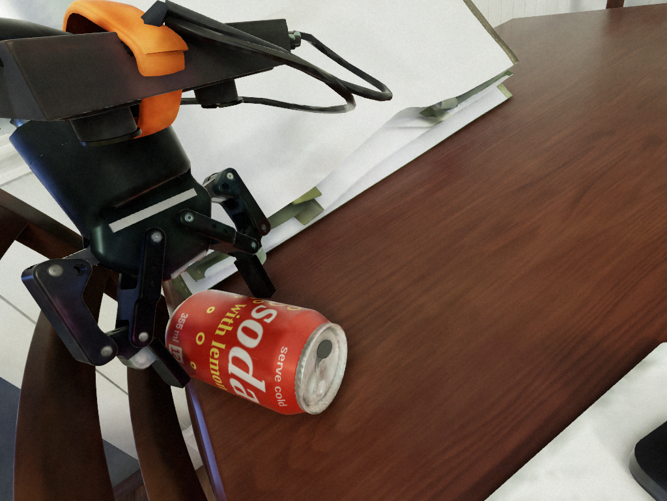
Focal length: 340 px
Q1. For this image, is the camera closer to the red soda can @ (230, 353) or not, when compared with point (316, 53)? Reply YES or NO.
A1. YES

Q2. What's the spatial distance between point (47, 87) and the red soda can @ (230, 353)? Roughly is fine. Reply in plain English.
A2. The Euclidean distance from point (47, 87) to the red soda can @ (230, 353) measures 0.16 m.

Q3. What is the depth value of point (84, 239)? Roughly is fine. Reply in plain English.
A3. The distance between the lens and point (84, 239) is 0.19 m.

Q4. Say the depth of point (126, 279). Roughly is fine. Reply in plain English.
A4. The photo places point (126, 279) at a depth of 0.21 m.

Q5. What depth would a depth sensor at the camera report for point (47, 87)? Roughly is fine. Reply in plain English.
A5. Point (47, 87) appears at a camera distance of 0.10 m.

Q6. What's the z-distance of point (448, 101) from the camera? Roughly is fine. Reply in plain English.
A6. Point (448, 101) has a depth from the camera of 0.42 m.

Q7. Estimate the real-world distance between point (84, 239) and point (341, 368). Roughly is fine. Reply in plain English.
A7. The direct distance between point (84, 239) and point (341, 368) works out to 0.17 m.

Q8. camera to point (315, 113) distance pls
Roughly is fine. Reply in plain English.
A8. Looking through the camera, point (315, 113) is about 0.38 m away.

